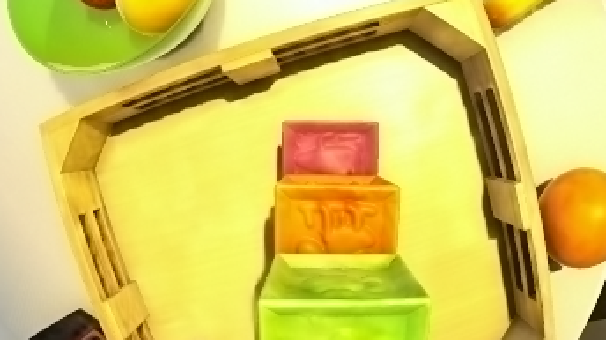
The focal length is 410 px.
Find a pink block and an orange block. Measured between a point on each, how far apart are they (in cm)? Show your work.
Pink block: at (316, 141), depth ≈ 22.7 cm
Orange block: at (349, 205), depth ≈ 17.2 cm
Gap in the image plane ≈ 3.2 cm
Depth gap = 22.7 − 17.2 = 5.5 cm
Total distance = √(gap in the image plane² + depth gap²) = √(3.2² + 5.5²) = 6.4 cm
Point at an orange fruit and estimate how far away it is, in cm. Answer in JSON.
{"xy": [599, 208], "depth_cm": 21.0}
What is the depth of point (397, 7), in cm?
22.4
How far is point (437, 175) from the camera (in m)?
0.28
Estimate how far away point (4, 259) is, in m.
0.30
